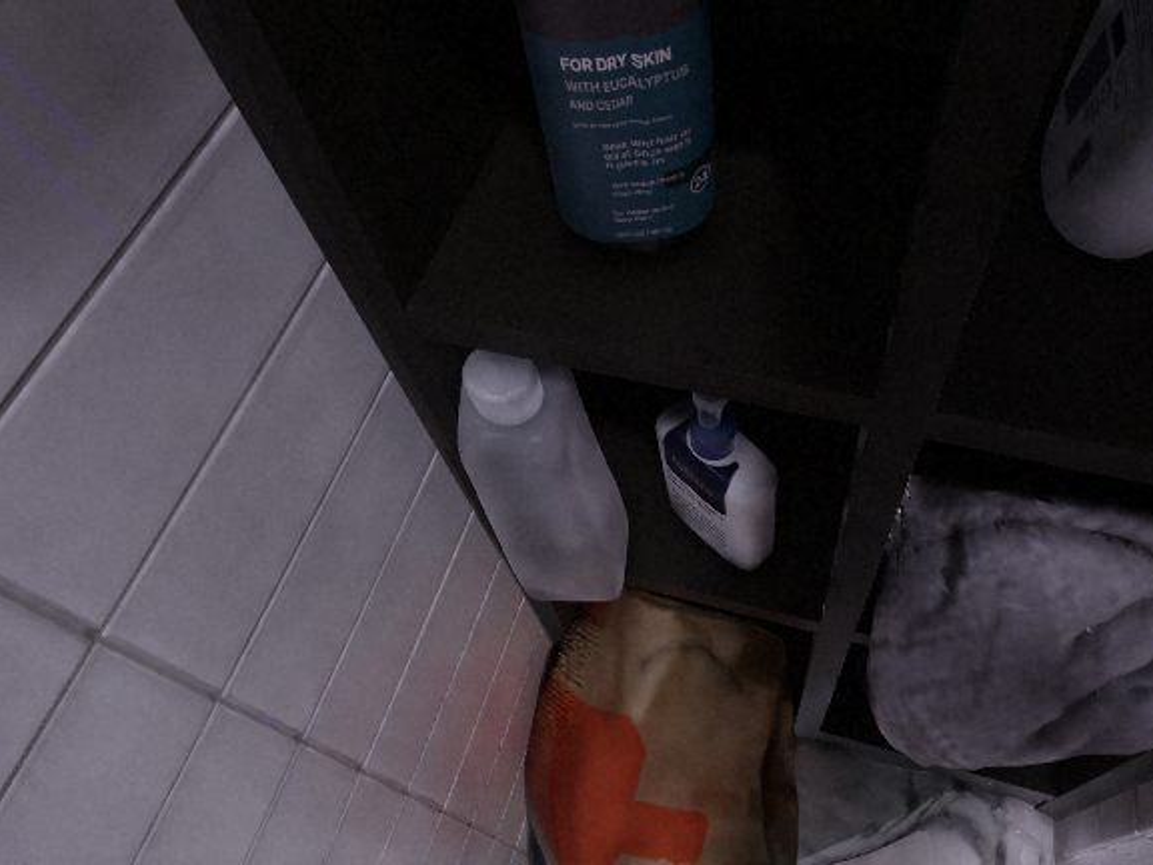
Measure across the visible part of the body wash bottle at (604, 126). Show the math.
True span ≈ 6.1 cm
Edges: (542, 129), (714, 121)
Span in pixels = √((714 − 542)² + (129 − 121)²) = 172 px
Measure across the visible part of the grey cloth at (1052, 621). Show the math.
True span ≈ 15.8 cm
Edges: (1046, 762), (1059, 474)
Span in pixels = √((1059 − 1046)² + (762 − 474)²) = 288 px
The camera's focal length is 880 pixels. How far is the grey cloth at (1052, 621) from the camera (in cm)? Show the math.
Distance from the camera = focal length × true span ÷ span in pixels = 880 × 15.8 ÷ 288 = 48.3 cm
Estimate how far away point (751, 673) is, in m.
0.58
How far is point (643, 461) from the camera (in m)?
0.58
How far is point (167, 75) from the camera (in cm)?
25.4
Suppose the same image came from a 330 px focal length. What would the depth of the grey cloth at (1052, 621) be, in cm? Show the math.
Distance from the camera = focal length × true span ÷ span in pixels = 330 × 15.8 ÷ 288 = 18.1 cm
